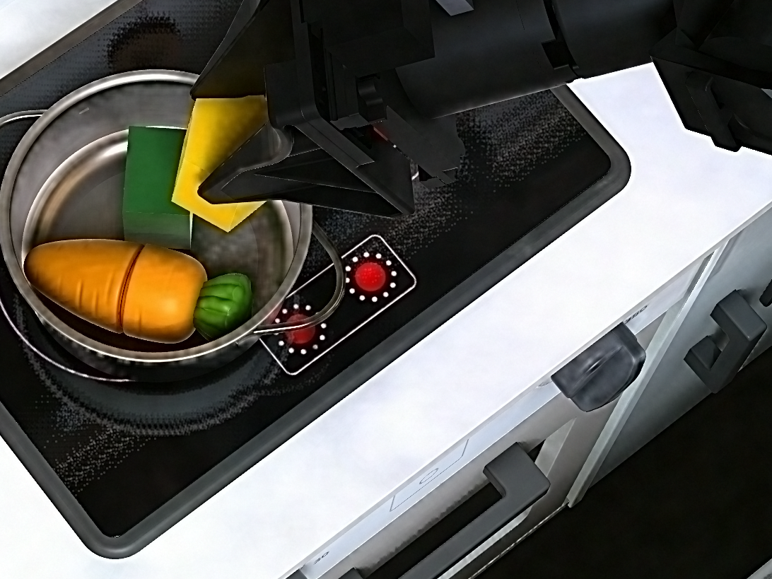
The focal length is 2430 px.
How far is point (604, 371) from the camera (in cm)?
105.3
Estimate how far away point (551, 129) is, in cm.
102.3
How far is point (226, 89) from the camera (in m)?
0.885
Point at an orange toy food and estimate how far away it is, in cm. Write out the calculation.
Position in the image: (73, 264)
Edges: (69, 312), (88, 238)
Apparent size = √((88 − 69)² + (312 − 238)²) = 76 px
True size ≈ 3.0 cm
Depth = focal length × true size ÷ apparent size = 2430 × 3.0 ÷ 76 = 95.9 cm
